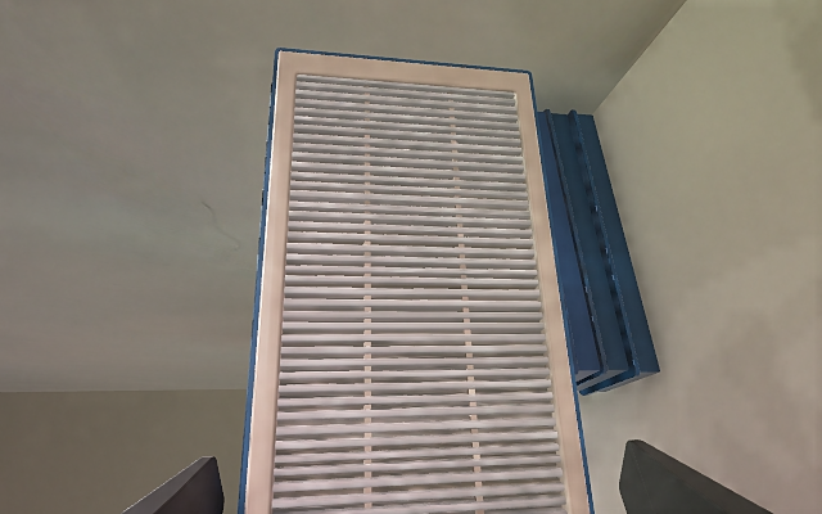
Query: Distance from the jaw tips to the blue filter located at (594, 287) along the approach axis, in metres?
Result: 0.198 metres.
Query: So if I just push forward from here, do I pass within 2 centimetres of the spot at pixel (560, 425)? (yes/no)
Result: No.
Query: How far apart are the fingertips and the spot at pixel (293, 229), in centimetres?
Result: 6.7 centimetres.
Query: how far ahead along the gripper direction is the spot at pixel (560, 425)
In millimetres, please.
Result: 13 millimetres.
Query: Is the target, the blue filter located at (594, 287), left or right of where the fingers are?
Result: Right.
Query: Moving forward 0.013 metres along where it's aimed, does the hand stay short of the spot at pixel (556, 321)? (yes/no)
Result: Yes.
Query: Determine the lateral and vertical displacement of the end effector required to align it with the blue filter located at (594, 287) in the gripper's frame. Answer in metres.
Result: Right 0.120 metres and down 0.046 metres.
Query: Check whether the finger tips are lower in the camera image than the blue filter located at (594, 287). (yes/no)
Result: Yes.
